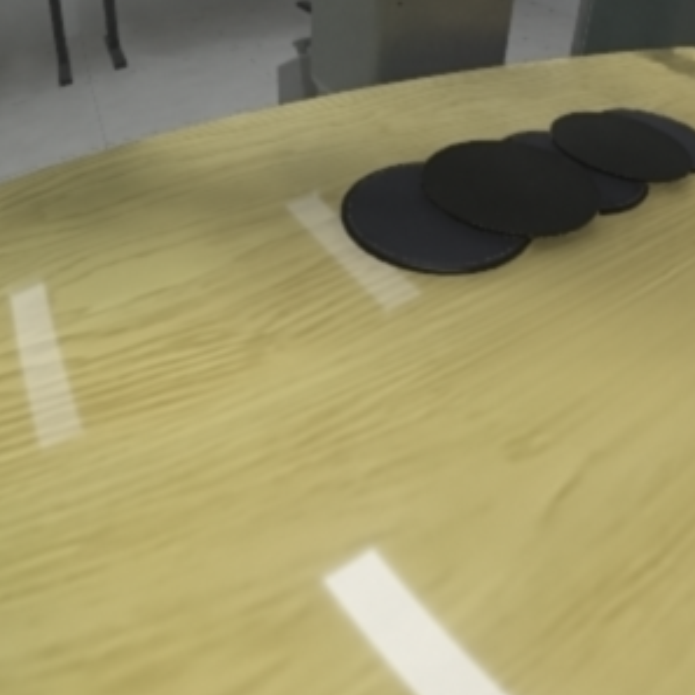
Checking: how far is the black coaster located at <600, 136> from the point at <469, 572>? -> 339 mm.
nearer the camera? the point at <490, 588> or the black coaster located at <600, 136> -> The point at <490, 588>.
Work out how far the point at <511, 618> is from the camera's viewpoint. -> 168 mm.
I need to know if the point at <462, 296> is closer than 600 mm to the camera. -> Yep.
How far from the camera would you say the point at <569, 338> is? -> 251 mm.
Compare the depth of the point at <469, 572> and the point at <504, 162>; which is closer to the camera? -> The point at <469, 572>.
How far away does the point at <338, 654> sit from the point where this was shot? -> 164 mm.
